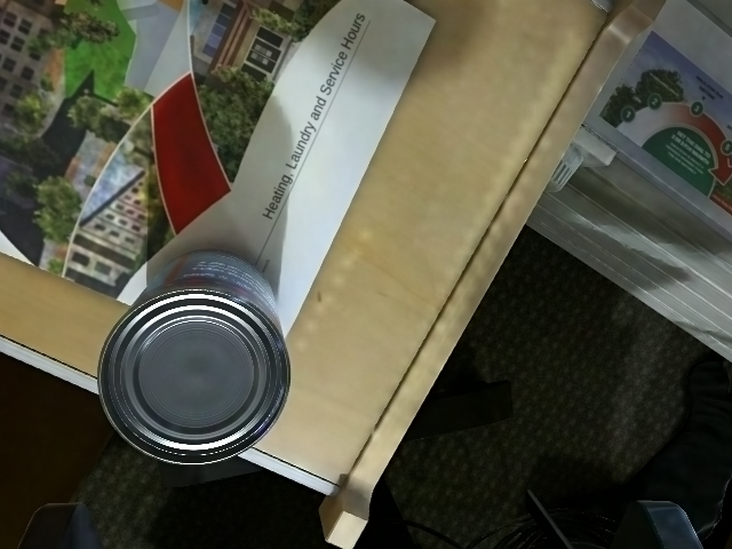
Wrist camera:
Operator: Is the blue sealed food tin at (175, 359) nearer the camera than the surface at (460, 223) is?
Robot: yes
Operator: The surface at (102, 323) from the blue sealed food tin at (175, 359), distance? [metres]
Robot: 0.125 m
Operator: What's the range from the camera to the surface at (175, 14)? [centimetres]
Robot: 30.8 cm
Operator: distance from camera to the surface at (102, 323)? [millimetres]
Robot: 330 mm
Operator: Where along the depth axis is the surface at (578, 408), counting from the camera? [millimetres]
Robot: 1211 mm
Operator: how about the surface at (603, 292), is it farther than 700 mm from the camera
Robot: yes
